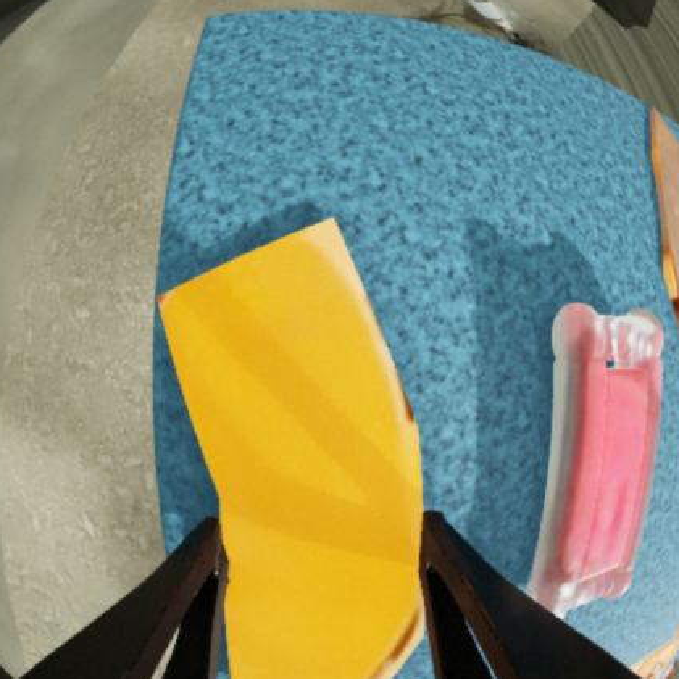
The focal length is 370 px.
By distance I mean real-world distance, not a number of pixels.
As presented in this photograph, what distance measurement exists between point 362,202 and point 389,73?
0.060 m

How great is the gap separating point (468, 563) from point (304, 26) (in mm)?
186

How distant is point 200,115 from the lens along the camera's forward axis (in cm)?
10.5

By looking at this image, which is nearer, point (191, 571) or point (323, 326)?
point (191, 571)

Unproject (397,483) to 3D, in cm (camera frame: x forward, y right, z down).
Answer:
(9.2, 1.6, 3.8)

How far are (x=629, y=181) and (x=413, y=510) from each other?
0.553 ft

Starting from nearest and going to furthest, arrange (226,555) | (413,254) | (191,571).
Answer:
(191,571) < (226,555) < (413,254)

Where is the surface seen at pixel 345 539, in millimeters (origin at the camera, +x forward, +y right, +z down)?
(89, 2, 54)

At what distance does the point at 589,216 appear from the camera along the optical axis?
117 millimetres

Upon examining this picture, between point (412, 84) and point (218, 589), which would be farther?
point (412, 84)

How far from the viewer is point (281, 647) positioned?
0.274 feet

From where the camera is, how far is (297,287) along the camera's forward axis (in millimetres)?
97

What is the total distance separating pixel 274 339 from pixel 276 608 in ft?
0.259

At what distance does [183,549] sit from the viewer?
0.230ft

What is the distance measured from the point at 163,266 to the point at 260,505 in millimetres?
75

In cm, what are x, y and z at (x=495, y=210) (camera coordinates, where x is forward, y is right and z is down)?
(11.2, 5.3, -4.4)

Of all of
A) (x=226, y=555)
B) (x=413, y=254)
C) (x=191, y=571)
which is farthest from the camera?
(x=413, y=254)

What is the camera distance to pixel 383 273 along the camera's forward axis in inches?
4.19

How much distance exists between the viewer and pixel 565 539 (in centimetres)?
8.8

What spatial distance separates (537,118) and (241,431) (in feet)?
0.529

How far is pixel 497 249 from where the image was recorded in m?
0.111

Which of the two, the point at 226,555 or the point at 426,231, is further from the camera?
the point at 426,231

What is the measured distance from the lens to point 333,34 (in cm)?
11.2
